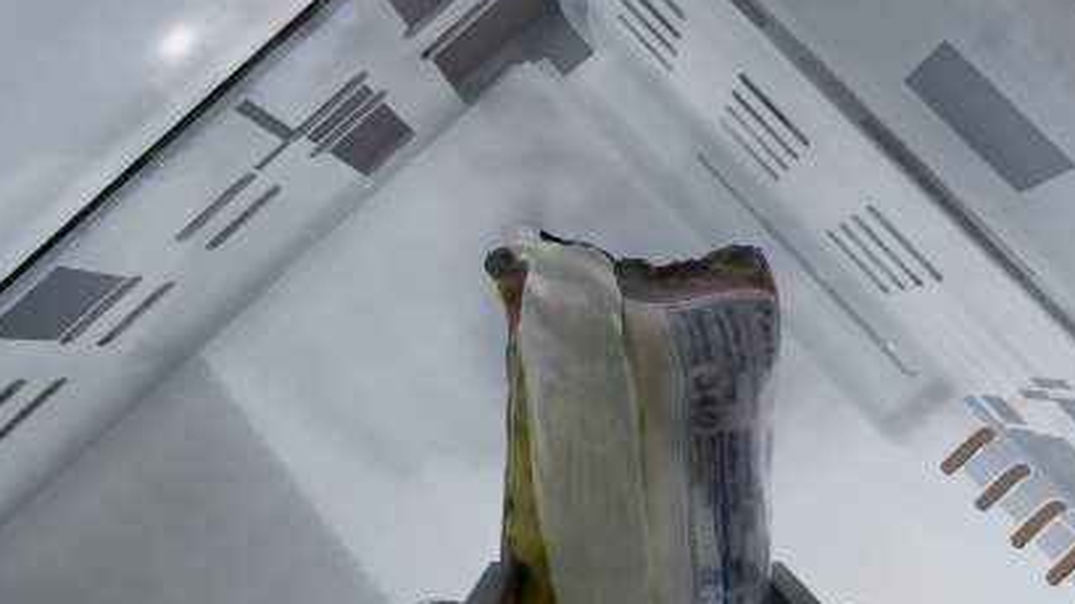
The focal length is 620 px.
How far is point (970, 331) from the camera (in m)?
0.175
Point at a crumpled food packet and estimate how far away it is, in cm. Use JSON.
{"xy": [646, 352], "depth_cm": 11.8}
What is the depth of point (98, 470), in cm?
22.3
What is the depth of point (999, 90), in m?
0.114
